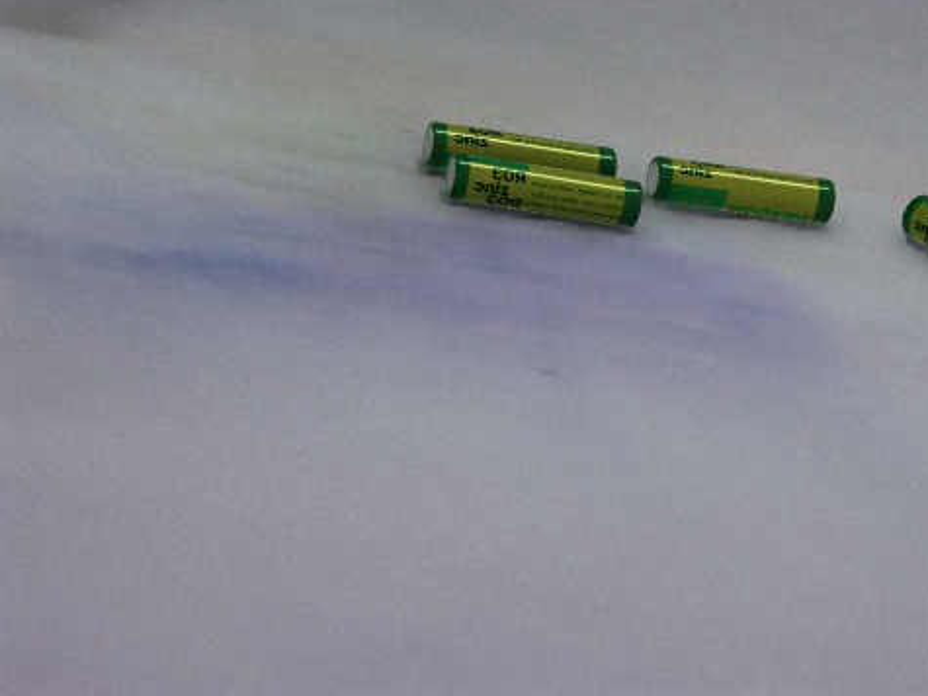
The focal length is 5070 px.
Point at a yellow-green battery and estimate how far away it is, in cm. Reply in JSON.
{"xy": [594, 200], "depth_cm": 110.8}
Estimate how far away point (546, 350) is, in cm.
102.8
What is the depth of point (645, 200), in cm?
113.8
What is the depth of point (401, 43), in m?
1.209
